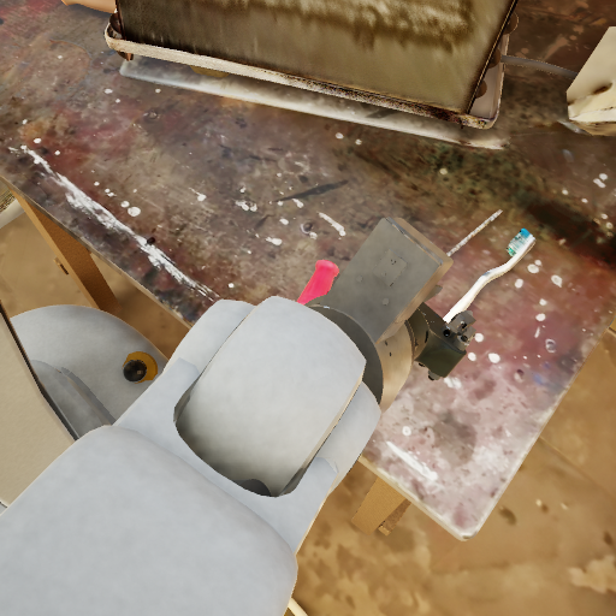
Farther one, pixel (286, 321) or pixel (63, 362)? pixel (63, 362)
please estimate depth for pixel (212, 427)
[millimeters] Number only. 258
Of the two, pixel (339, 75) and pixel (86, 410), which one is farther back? pixel (86, 410)
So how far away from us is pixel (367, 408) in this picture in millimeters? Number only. 281
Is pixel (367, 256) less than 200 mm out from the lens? No.
